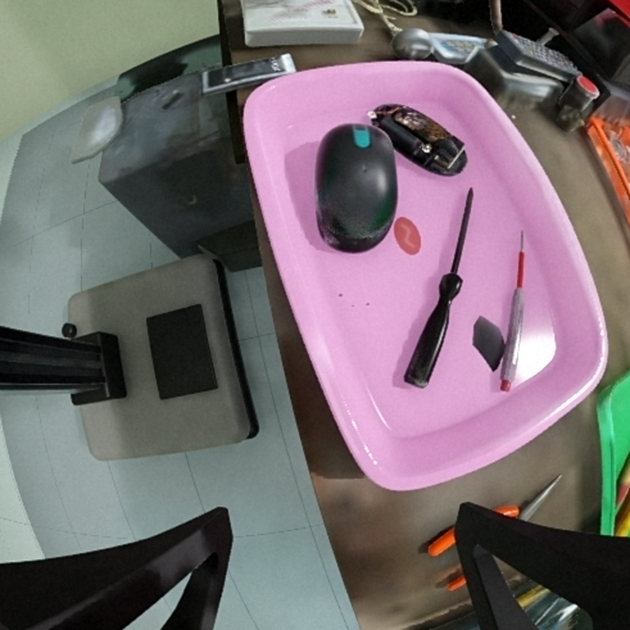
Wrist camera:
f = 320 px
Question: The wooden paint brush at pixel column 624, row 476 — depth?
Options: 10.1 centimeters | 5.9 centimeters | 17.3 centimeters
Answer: 17.3 centimeters

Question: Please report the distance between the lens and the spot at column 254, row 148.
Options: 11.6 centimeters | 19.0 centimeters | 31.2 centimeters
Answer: 19.0 centimeters

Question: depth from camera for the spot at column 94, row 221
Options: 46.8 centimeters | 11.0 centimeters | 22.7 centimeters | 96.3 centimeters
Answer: 96.3 centimeters

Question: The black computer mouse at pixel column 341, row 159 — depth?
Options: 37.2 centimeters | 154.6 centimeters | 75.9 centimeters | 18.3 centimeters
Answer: 18.3 centimeters

